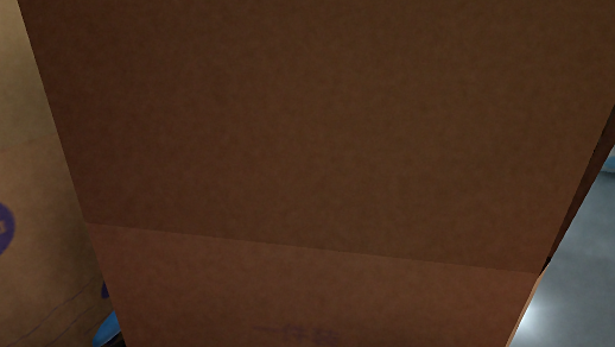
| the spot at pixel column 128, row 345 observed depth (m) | 0.082 |
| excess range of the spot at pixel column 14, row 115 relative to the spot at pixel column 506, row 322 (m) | 0.030 |
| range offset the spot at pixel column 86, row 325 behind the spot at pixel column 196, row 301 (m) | 0.053 |
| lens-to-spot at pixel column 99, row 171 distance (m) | 0.060 |
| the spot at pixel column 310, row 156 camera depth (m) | 0.054 |
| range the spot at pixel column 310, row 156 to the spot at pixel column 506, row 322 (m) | 0.049 |
